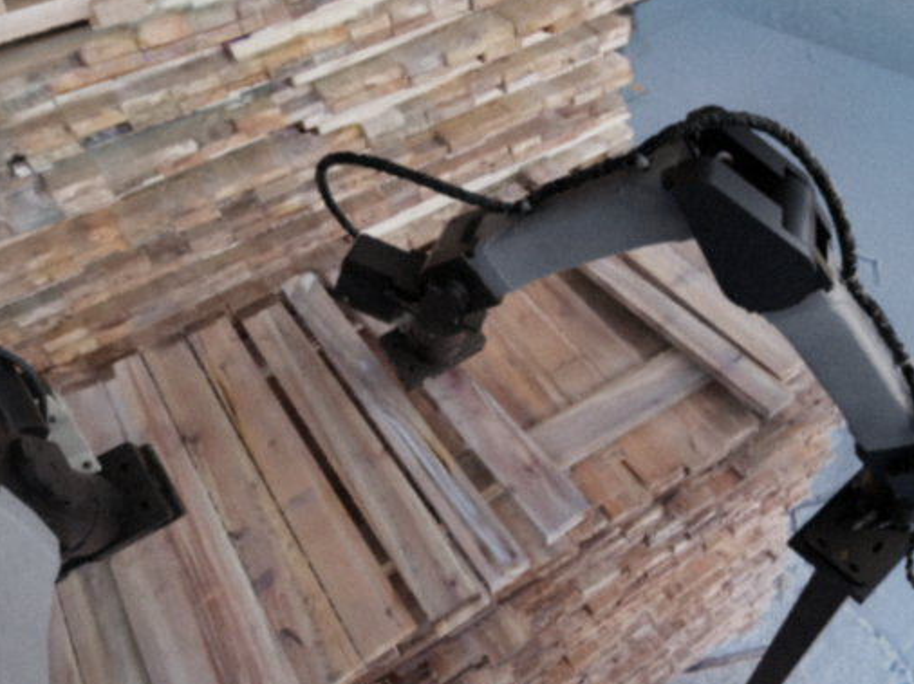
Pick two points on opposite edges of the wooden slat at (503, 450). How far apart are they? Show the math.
Actual size ≈ 5.7 cm
Edge pixels: (484, 467), (524, 433)
Size in the image = √((524 − 484)² + (467 − 433)²) = 52 px
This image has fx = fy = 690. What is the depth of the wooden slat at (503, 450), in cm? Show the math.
Depth = focal length × actual size ÷ size in the image = 690 × 5.7 ÷ 52 = 75.6 cm
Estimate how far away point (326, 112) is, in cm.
85.7
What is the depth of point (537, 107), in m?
0.997
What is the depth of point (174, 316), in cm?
93.9
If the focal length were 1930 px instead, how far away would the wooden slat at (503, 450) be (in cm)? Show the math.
Depth = focal length × actual size ÷ size in the image = 1930 × 5.7 ÷ 52 = 211.6 cm
